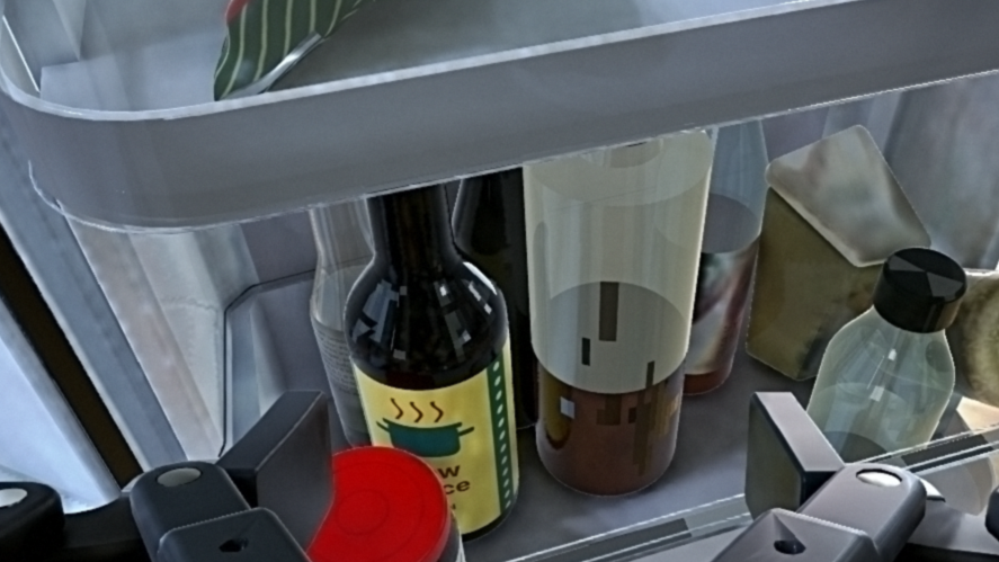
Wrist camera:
Q: How far is the surface at (261,377) from where the fingertips are?
A. 519 mm
B. 277 mm
A: B
Q: Robot, how far forward along the tool axis is the surface at (601,514) from your fingertips?
A. 246 mm
B. 422 mm
A: A
Q: If I wanted my jaws lined up with the surface at (452,506), how far would I slide sideways?
A. left by 47 mm
B. right by 47 mm
A: A
Q: Sideways and up-down adjustment to point the claw at the surface at (601,514)?
A. left by 22 mm / down by 142 mm
B. right by 22 mm / down by 142 mm
C. right by 22 mm / up by 142 mm
D. left by 22 mm / up by 142 mm
A: B
Q: Report the surface at (452,506)'s offset above or below the gripper's aim line in the gripper's own frame.
A. down by 120 mm
B. up by 120 mm
A: A
Q: how far do the fingers have to go forward to get to the surface at (452,506)
A. 125 mm
B. 210 mm
A: B
